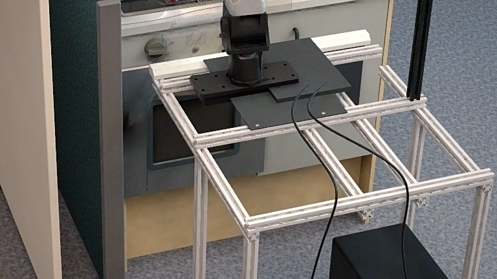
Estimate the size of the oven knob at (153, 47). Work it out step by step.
True span ≈ 4.2 cm
Edges: (145, 52), (164, 43)
Span in pixels = sqrt((164 - 145)^2 + (52 - 43)^2) = 21 px
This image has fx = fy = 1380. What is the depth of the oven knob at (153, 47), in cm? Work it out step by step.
Depth = focal length * true span / span in pixels = 1380 * 4.2 / 21 = 276.0 cm
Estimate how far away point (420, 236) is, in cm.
325.7
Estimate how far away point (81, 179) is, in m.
3.07
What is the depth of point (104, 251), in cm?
284.1
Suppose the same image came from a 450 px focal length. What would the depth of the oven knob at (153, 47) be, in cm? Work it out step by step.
Depth = focal length * true span / span in pixels = 450 * 4.2 / 21 = 90.0 cm
